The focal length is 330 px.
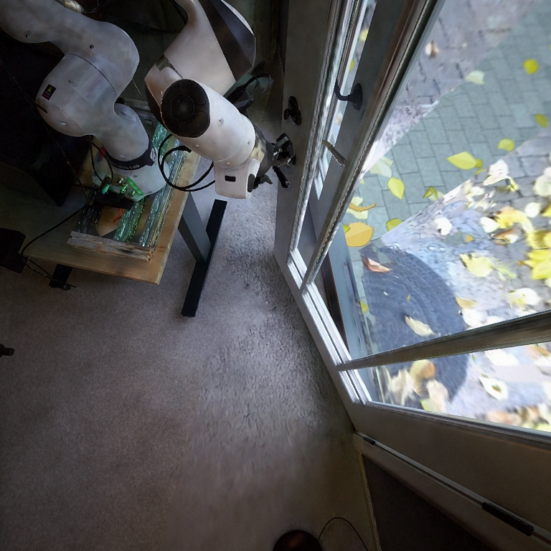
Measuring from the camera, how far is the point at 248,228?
5.851 feet

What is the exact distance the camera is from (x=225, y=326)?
1622 millimetres

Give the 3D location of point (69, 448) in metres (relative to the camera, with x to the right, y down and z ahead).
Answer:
(-0.887, 0.744, 1.442)

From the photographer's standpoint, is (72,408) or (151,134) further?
(72,408)

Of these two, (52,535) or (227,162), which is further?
(52,535)

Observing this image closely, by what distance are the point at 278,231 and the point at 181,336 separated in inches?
27.51

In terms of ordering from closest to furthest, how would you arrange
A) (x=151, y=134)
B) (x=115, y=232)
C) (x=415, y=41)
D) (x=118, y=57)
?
(x=415, y=41)
(x=118, y=57)
(x=115, y=232)
(x=151, y=134)

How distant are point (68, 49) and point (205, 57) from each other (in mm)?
384

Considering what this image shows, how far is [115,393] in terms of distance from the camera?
151.5 cm

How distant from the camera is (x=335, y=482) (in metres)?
1.431

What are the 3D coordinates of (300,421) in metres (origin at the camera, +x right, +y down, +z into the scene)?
(0.114, 0.655, 1.501)

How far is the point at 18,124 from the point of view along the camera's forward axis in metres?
0.869

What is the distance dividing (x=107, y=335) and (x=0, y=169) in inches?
34.90

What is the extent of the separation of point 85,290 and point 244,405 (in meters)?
0.959

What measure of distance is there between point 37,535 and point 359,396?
1404mm

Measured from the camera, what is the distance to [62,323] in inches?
63.14

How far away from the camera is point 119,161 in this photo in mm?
859

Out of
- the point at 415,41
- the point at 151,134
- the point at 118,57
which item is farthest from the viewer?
the point at 151,134

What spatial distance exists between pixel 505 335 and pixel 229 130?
440 mm

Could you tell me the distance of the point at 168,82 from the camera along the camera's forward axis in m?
0.446

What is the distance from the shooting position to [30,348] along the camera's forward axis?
1564 millimetres

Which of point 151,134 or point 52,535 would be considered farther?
point 52,535

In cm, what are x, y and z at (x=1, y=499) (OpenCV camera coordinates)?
(-113.1, 92.4, 137.8)
